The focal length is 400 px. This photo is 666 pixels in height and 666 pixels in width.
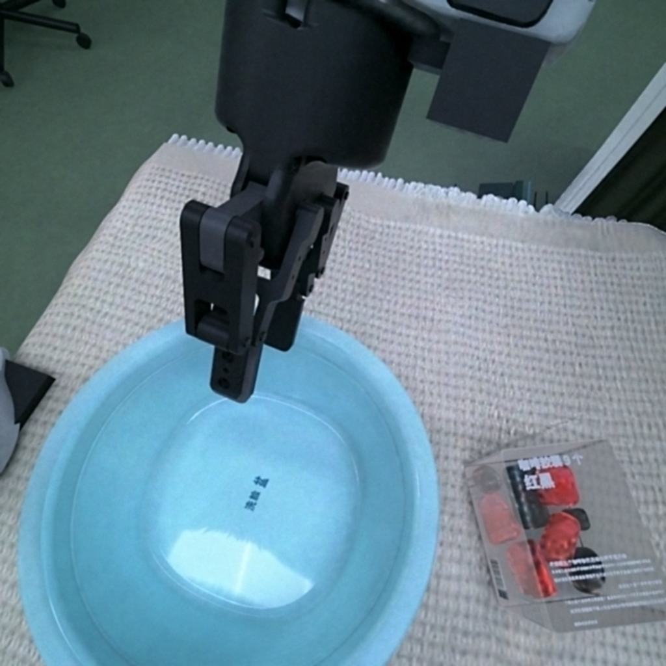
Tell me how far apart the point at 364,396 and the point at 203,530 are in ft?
0.553

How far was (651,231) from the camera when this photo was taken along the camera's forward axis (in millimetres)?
483

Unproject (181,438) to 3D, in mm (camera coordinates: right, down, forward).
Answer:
(-134, 93, 355)

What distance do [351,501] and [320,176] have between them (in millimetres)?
264

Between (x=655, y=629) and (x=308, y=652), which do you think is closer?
(x=308, y=652)

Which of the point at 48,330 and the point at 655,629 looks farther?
the point at 48,330

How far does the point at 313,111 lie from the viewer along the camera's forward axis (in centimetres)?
13.8

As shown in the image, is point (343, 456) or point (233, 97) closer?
point (233, 97)

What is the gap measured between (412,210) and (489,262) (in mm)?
109

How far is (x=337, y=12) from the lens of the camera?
4.91 inches

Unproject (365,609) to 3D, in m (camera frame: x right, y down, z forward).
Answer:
(0.020, 0.173, 0.252)

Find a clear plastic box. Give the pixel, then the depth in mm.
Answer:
(568, 542), 261 mm

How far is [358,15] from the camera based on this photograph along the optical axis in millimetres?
126

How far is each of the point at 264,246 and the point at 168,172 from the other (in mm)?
401

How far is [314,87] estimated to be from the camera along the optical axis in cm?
13.5

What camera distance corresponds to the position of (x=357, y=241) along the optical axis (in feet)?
1.510

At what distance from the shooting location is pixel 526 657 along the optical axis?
0.982 ft

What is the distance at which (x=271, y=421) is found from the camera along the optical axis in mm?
363
